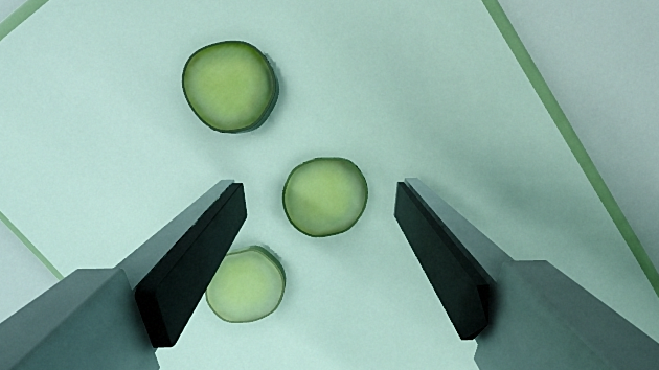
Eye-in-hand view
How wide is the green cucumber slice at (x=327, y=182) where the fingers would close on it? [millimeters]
It measures about 33 mm.
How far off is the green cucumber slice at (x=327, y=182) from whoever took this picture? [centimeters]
The green cucumber slice at (x=327, y=182) sits about 9.6 cm away.
